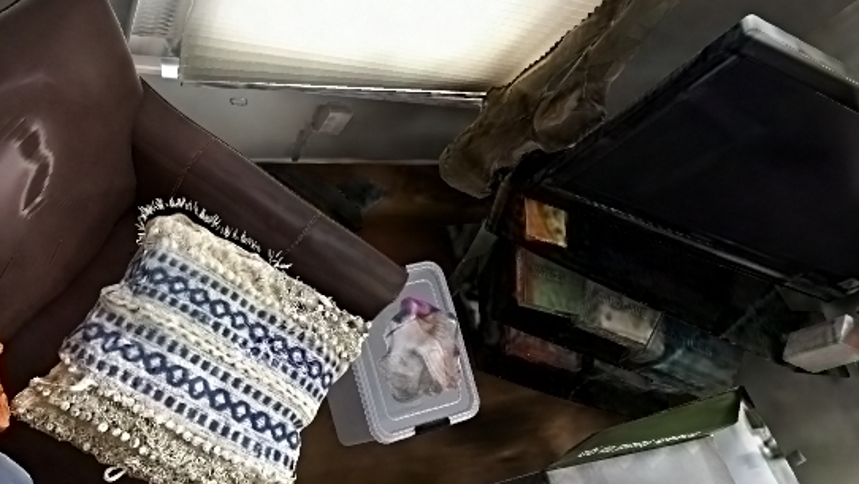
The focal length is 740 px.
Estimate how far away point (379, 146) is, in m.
2.416
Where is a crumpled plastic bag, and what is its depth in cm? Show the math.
Location: (411, 351)
Opposite edges: (415, 298), (419, 395)
Size in the image = sqrt((419 - 415)**2 + (395 - 298)**2) = 97 px
True size ~ 25.4 cm
Distance from the camera = focal length * true size / size in the image = 740 * 25.4 / 97 = 193.8 cm
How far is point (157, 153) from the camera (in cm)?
144.7
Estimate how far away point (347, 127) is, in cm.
225.0
